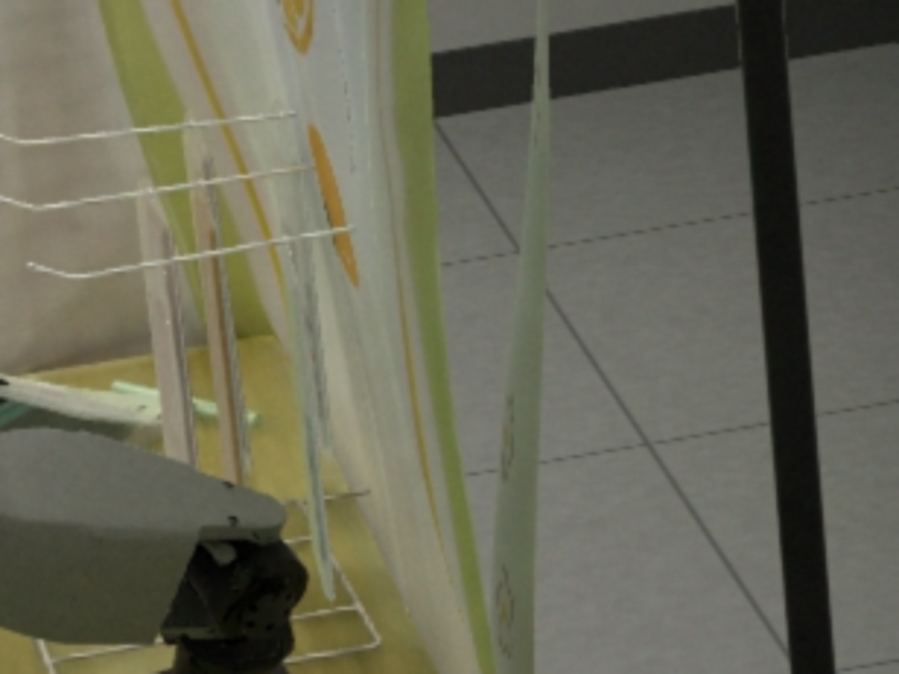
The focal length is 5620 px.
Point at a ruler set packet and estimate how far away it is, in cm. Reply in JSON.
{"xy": [310, 474], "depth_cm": 354.1}
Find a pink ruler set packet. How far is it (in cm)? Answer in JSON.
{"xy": [185, 430], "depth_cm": 365.4}
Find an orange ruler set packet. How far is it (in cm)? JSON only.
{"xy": [223, 395], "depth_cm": 367.2}
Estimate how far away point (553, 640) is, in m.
5.36
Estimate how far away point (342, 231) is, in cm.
352.4
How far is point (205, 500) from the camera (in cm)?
320.5
